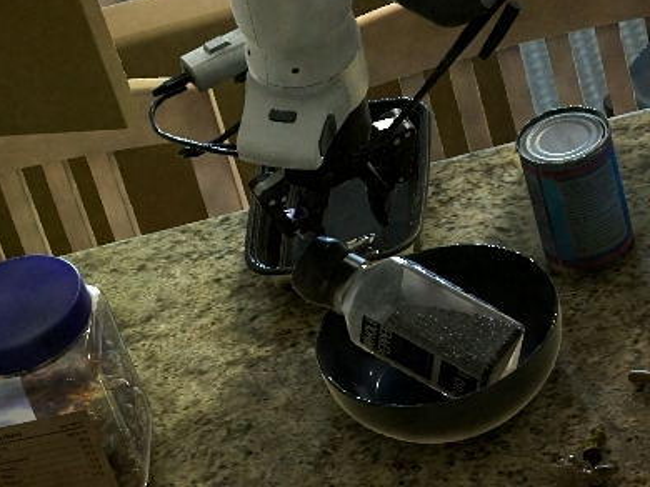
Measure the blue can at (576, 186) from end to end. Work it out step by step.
Real size ≈ 13.3 cm
Endpoints: (555, 108), (599, 271)
Size in the image = √((599 - 555)² + (271 - 108)²) = 169 px
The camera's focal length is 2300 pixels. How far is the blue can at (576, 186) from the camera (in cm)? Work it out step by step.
Depth = focal length · real size / size in the image = 2300 · 13.3 / 169 = 181.0 cm
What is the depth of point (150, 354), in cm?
189.5
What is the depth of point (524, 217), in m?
1.899
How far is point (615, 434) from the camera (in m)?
1.664
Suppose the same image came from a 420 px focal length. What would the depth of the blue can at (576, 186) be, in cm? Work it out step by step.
Depth = focal length · real size / size in the image = 420 · 13.3 / 169 = 33.1 cm
